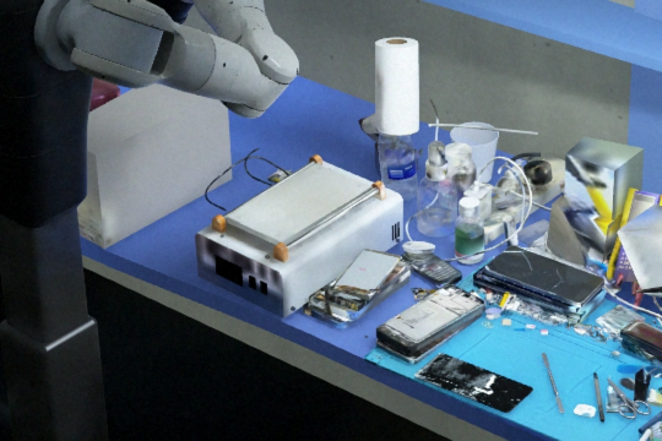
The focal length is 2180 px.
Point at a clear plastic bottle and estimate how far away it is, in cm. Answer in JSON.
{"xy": [435, 216], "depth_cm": 351.6}
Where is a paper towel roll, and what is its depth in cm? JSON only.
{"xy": [389, 93], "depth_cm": 352.5}
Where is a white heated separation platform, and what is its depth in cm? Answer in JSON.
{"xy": [326, 223], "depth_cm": 338.9}
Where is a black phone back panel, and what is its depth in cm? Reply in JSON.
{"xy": [462, 374], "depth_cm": 321.1}
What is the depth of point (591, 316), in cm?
332.7
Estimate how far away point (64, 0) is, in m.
3.09
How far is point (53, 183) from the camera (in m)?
3.27
